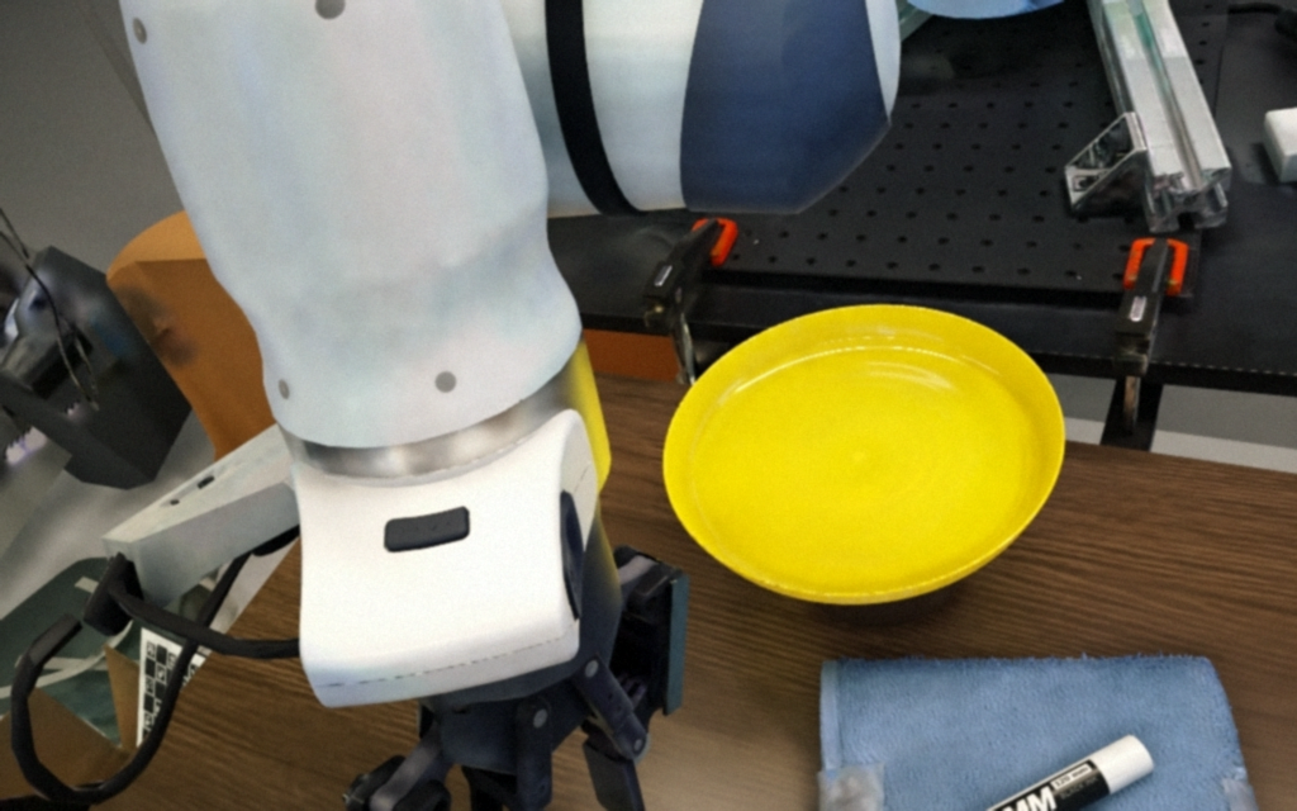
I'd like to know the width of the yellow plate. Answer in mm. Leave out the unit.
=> 184
